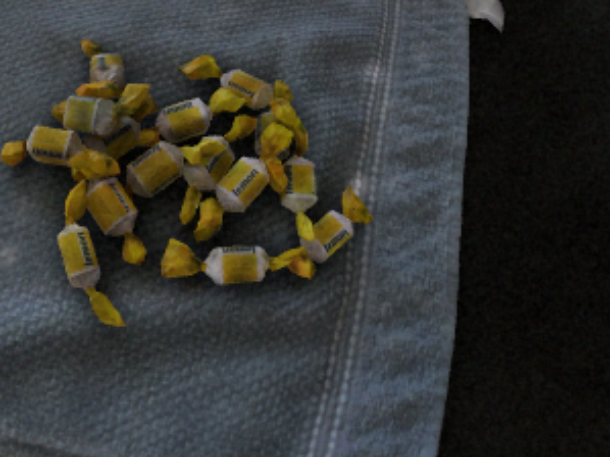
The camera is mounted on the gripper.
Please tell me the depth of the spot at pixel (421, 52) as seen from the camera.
about 28.7 centimeters
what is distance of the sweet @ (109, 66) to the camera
about 18.4 centimeters
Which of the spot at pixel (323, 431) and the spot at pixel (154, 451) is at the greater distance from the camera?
the spot at pixel (323, 431)
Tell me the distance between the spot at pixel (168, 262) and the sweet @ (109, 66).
about 8.7 centimeters
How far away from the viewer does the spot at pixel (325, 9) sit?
about 27.0 centimeters
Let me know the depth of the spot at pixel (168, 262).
about 18.1 centimeters
